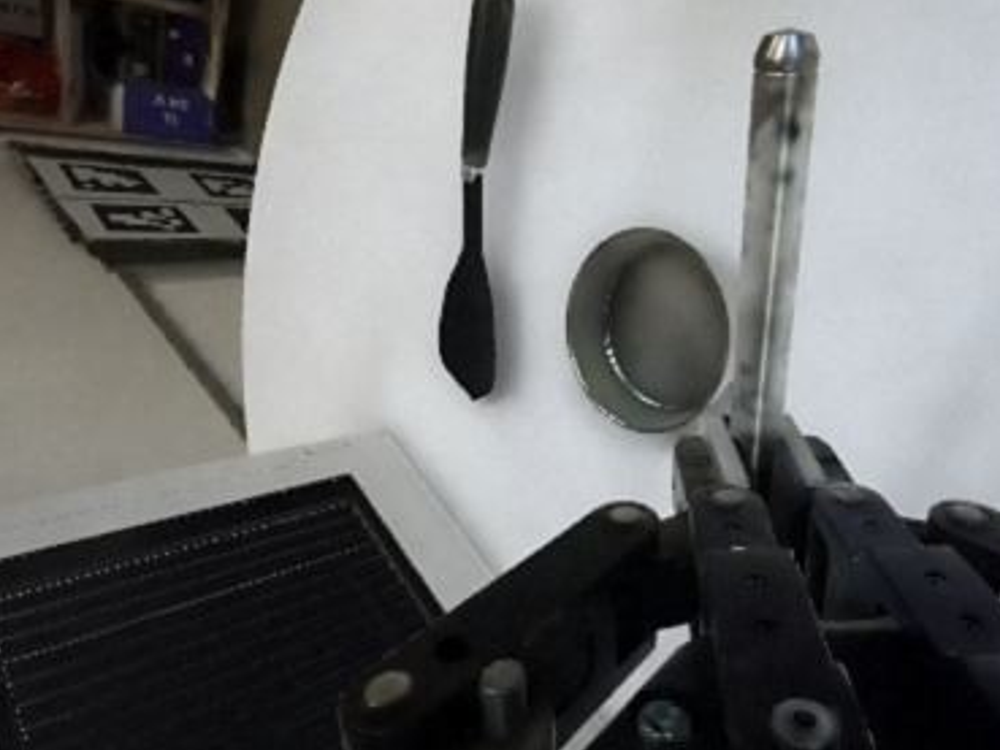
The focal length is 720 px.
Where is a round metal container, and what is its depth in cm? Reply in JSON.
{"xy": [654, 377], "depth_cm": 35.7}
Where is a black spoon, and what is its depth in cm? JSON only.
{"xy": [472, 326], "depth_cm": 42.4}
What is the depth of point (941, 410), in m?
0.272
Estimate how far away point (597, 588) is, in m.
0.104
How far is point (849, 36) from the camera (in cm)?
27.7
